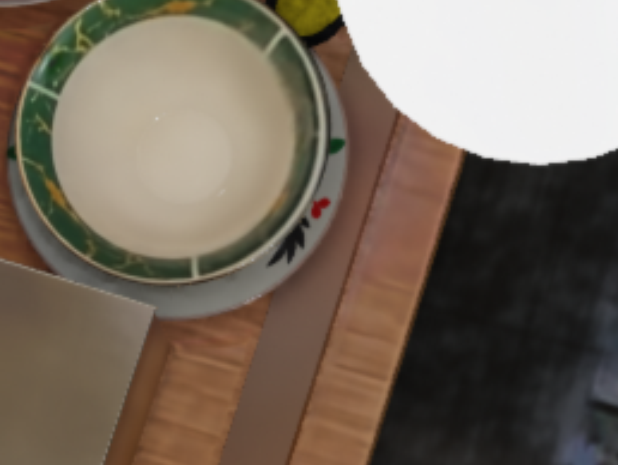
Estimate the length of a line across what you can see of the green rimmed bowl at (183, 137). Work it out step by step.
Physical size ~ 17.6 cm
Edge pixels: (14, 133), (329, 133)
Apparent size = 329 - 14 = 315 px
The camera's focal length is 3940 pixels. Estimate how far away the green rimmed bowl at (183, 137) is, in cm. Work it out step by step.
Distance from the camera = focal length * physical size / apparent size = 3940 * 17.6 / 315 = 220.1 cm
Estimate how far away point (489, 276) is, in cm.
293.3
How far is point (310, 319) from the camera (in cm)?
221.1
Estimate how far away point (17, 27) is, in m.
2.290
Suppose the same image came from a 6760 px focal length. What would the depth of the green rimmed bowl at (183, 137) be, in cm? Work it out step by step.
Distance from the camera = focal length * physical size / apparent size = 6760 * 17.6 / 315 = 377.7 cm
